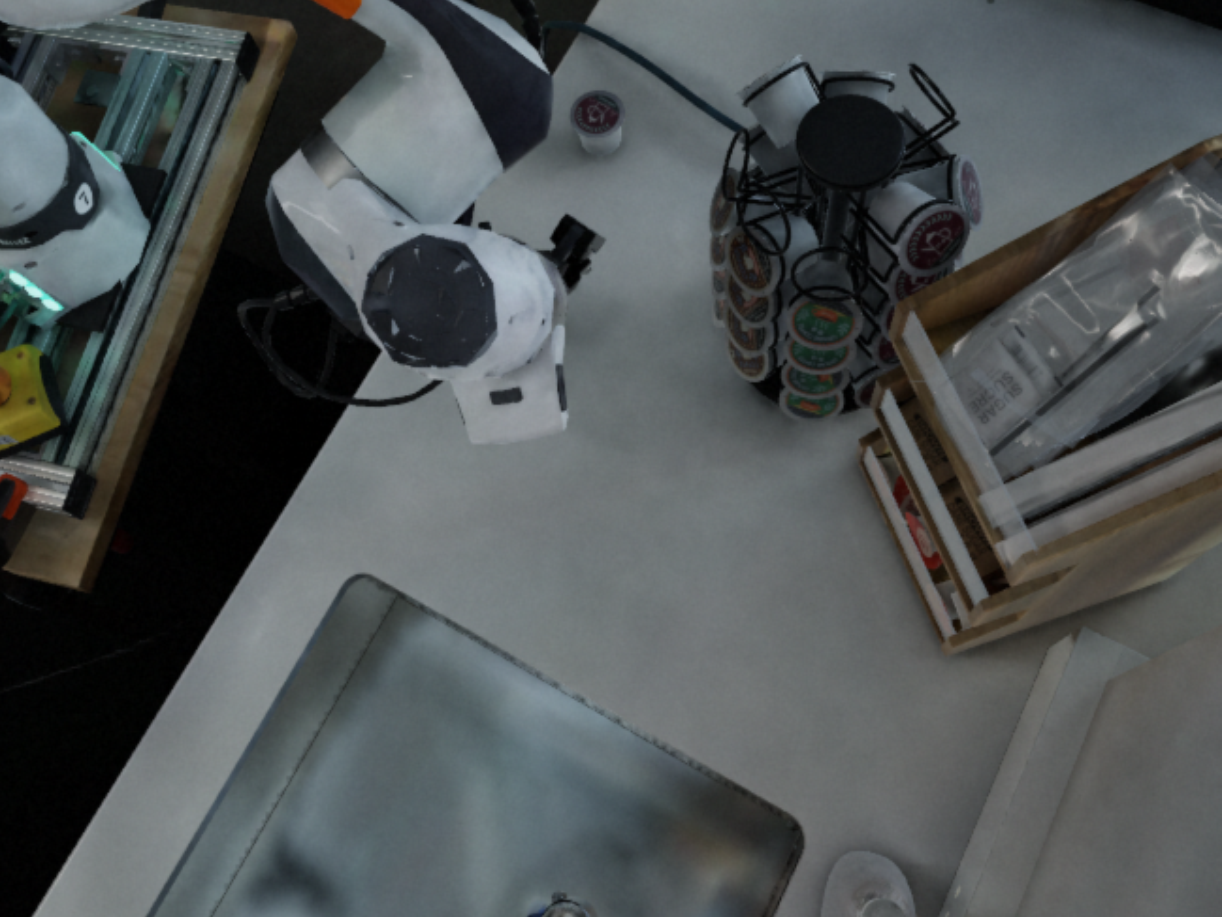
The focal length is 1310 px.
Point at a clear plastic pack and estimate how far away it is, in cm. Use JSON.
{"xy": [1076, 343], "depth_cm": 72.8}
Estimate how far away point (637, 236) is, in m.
1.179
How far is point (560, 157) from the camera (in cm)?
122.5
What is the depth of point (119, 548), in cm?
130.7
